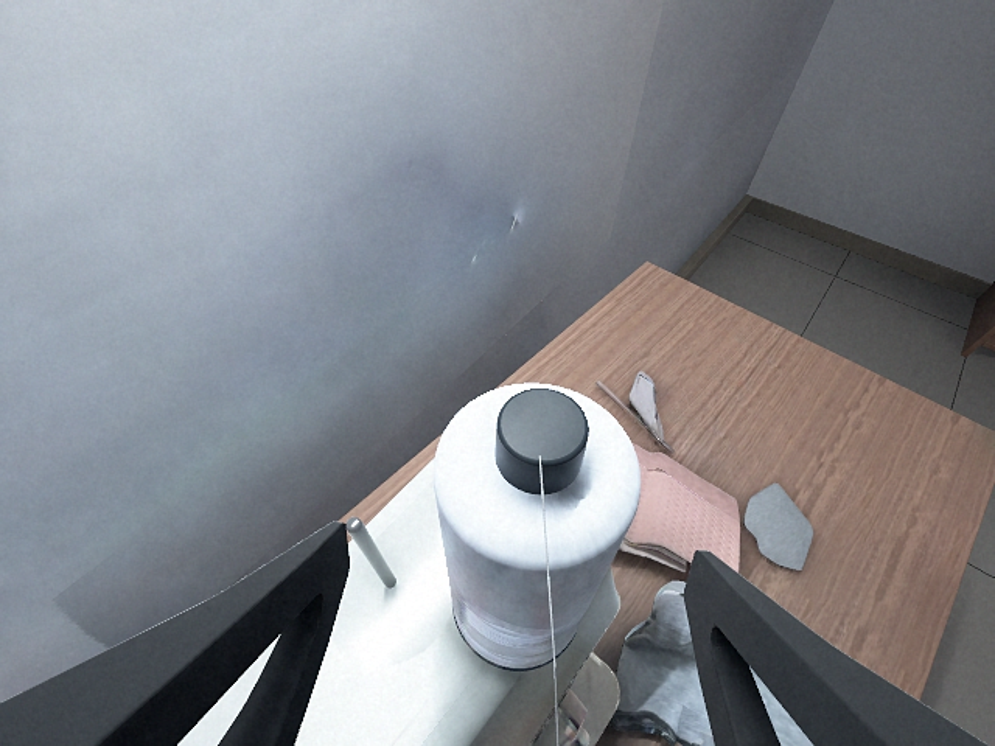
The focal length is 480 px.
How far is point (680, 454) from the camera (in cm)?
52.6
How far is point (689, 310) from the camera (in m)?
0.663
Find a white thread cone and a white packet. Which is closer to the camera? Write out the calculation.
White thread cone: at (579, 493), depth ≈ 9.7 cm
White packet: at (641, 395), depth ≈ 55.3 cm
Compare the depths: 9.7 < 55.3
Closer to the camera: white thread cone
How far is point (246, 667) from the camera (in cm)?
7.1
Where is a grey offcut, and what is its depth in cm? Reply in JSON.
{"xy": [778, 532], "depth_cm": 46.1}
